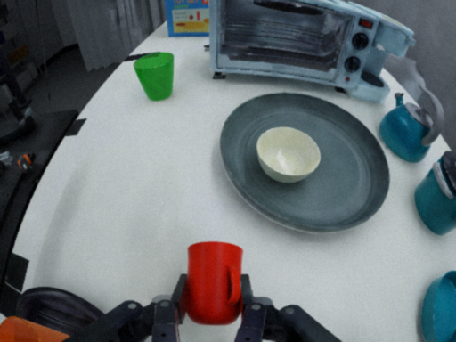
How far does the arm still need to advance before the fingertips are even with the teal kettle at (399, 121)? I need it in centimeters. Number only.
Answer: 15.5
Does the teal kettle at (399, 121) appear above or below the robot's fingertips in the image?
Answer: Above
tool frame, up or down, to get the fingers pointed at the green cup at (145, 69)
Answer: up
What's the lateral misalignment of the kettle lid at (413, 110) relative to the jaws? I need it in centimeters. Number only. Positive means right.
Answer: 35.1
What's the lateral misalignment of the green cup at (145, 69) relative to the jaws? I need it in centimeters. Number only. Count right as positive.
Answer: -13.0
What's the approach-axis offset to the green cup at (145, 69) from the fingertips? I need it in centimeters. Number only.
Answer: 18.4
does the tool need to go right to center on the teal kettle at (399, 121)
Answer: Yes
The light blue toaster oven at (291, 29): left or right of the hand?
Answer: right
